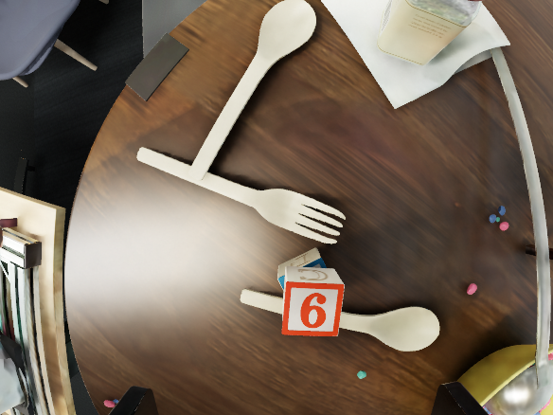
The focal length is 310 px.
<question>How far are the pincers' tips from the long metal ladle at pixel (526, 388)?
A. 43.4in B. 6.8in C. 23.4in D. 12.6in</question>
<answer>B</answer>
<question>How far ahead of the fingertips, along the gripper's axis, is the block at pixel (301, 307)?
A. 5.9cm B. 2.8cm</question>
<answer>A</answer>
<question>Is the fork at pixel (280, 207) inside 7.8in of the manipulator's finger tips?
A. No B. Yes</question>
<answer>B</answer>
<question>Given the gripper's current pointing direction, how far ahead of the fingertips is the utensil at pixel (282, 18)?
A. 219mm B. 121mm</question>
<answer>B</answer>
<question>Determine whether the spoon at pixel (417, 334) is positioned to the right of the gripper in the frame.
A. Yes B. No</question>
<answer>A</answer>
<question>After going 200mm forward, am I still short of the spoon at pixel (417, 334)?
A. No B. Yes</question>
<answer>A</answer>
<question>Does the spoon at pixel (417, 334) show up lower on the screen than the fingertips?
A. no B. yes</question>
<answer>A</answer>
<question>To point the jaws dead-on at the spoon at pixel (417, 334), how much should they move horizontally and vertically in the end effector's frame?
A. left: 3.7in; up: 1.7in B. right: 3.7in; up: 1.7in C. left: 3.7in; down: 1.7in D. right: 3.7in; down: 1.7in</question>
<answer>D</answer>
